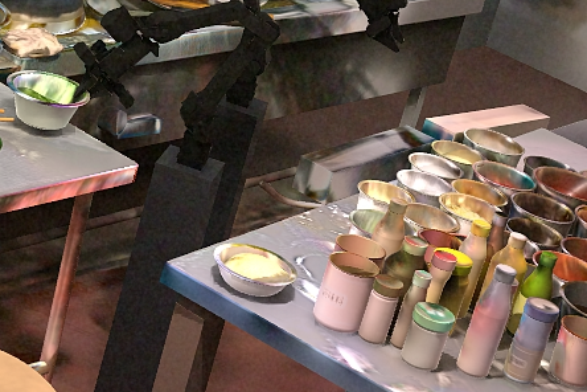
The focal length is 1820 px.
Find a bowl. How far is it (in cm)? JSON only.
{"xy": [242, 248], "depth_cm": 375.0}
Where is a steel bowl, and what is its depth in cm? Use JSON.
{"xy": [56, 115], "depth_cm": 407.1}
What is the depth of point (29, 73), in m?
4.18
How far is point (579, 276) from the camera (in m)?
4.05
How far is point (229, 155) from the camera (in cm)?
475.5
